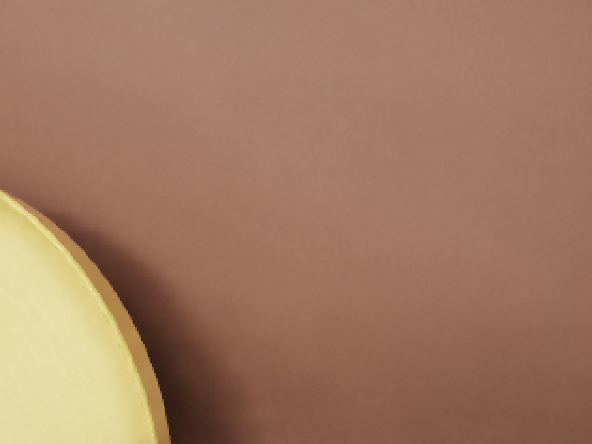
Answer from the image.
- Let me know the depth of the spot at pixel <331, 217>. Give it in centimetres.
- 17 cm
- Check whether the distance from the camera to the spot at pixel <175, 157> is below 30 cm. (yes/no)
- yes
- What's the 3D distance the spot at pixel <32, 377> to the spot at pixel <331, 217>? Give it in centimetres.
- 10 cm
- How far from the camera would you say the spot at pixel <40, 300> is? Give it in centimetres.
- 16 cm
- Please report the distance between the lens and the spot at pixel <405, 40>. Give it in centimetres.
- 17 cm
